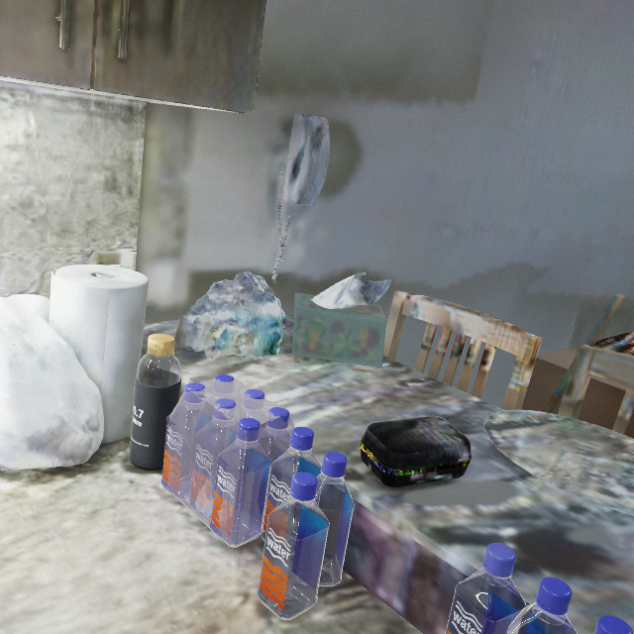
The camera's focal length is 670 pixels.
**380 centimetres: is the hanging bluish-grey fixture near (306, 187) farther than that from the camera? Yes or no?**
No

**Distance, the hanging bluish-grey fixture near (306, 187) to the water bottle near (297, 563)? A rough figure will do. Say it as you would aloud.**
Ninety-seven centimetres

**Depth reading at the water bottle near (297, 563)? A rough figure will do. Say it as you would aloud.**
Seventy-nine centimetres

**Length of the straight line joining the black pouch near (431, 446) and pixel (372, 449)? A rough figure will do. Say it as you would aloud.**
Eight centimetres

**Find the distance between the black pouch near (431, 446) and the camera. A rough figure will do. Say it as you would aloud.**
Ninety-three centimetres

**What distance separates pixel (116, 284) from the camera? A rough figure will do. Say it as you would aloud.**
One hundred twelve centimetres

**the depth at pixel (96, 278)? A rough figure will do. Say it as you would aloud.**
One hundred fourteen centimetres

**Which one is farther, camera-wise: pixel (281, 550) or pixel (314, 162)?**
Pixel (314, 162)

